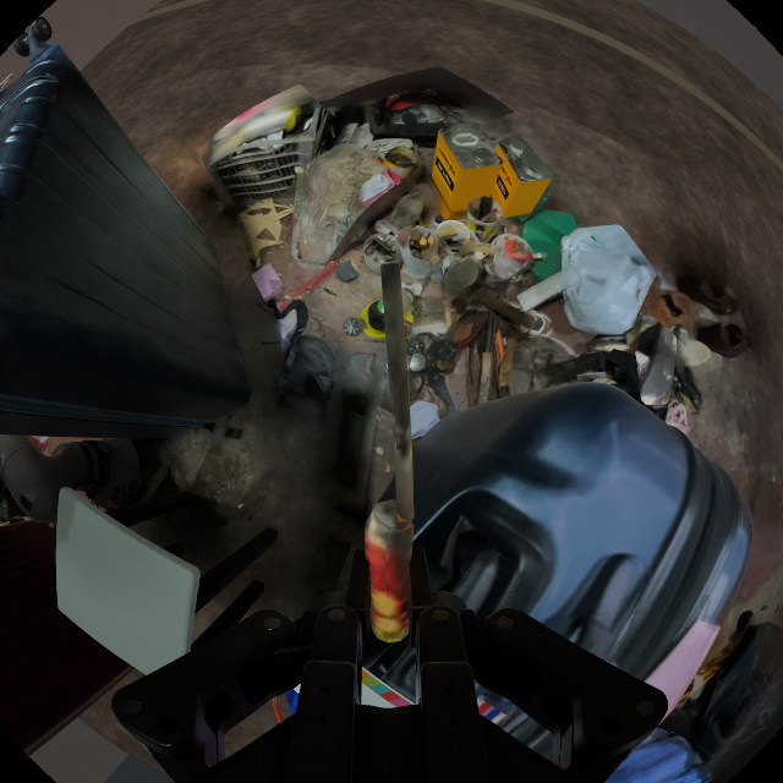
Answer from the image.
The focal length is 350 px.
Is the gripper going to be short of the low seat near <140, 591> even after moving 44 centimetres in the direction it points?
No.

how far is the low seat near <140, 591> off the gripper centerline, left or right? Report lengths in centimeters. Leave out the unit. Count right as positive.
-34.2

vertical offset, wrist-cam image, gripper line to the low seat near <140, 591>
Report lengths in centimeters. Leave out the unit. Count up as positive.
-22.9

